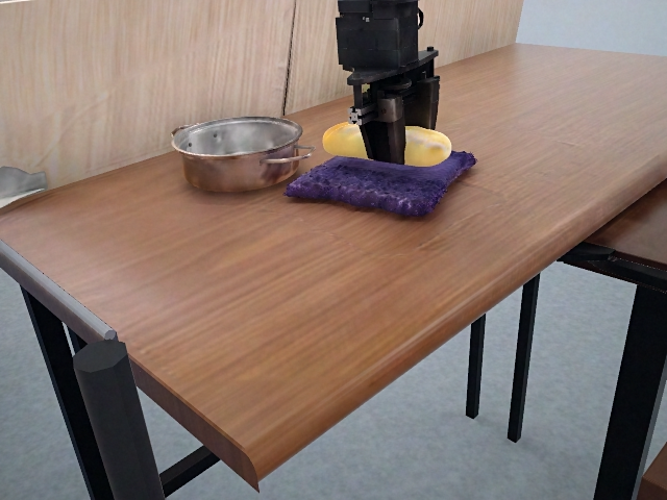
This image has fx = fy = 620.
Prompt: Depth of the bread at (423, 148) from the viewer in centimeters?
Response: 40.9 centimetres

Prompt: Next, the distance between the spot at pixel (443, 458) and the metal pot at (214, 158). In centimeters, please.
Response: 90.8 centimetres

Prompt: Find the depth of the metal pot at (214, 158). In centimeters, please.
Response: 44.8 centimetres

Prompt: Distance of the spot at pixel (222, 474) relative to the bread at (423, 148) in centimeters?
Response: 94.1 centimetres

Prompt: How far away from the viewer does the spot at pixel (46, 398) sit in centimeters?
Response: 138.8 centimetres

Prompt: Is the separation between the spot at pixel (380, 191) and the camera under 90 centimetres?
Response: yes

